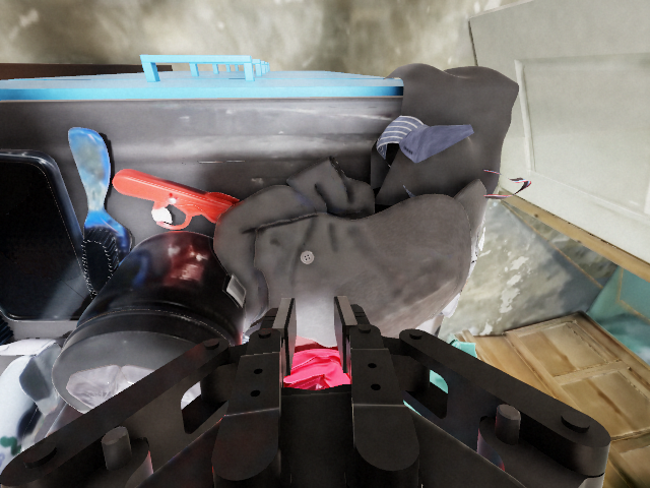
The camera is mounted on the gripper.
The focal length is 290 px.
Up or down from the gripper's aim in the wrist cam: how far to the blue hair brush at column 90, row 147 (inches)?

3.9 in up

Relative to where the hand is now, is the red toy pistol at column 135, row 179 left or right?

left

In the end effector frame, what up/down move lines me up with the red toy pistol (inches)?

3.0 in up

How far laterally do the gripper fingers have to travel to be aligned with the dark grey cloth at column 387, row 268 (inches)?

2.5 in right

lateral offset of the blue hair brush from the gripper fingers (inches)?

6.6 in left

